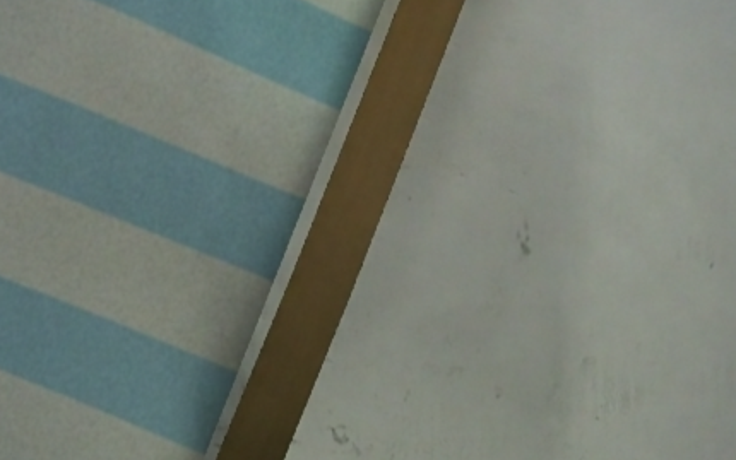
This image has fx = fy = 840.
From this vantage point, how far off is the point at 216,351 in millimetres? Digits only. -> 178
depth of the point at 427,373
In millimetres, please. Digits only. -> 284
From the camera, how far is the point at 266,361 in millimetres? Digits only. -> 152
